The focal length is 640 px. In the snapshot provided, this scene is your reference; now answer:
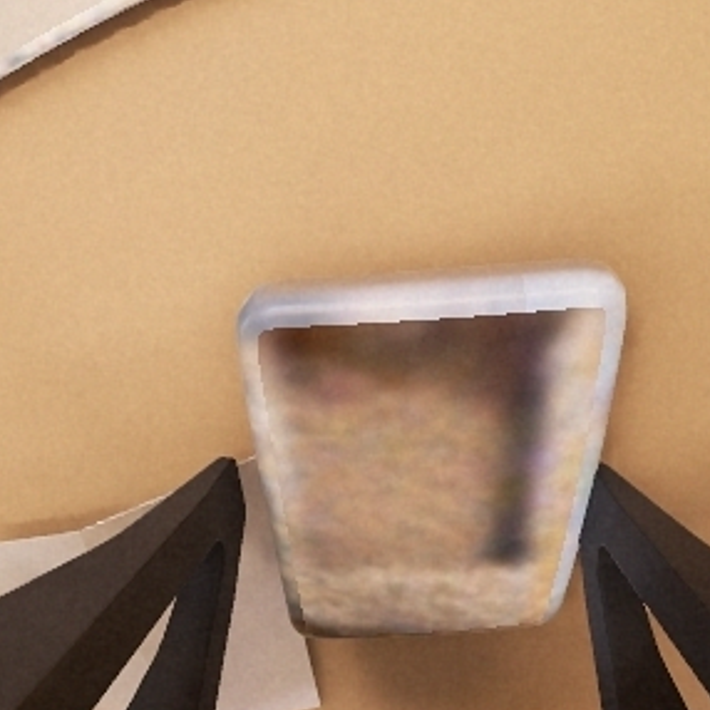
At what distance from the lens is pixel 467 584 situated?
117mm

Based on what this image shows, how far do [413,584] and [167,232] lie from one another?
0.077 m

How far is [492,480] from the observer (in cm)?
10.2

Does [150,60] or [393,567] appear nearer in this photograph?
[150,60]

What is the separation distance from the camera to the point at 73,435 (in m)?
0.119

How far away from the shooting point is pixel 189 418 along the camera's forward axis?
0.371ft

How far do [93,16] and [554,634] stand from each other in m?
0.158

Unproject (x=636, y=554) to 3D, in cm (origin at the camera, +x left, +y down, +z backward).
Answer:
(-3.7, 2.9, -8.0)

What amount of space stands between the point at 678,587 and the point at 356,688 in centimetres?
12.3

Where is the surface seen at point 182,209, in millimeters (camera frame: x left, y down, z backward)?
(26, -21, -91)

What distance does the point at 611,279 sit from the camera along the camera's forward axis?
3.24 inches

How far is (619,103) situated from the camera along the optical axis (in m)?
0.077

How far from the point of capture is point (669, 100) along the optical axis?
0.076 meters

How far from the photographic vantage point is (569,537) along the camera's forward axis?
0.108 metres

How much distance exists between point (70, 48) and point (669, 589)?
0.108m

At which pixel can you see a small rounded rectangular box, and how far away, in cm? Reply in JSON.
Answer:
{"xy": [403, 378], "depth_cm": 9.2}
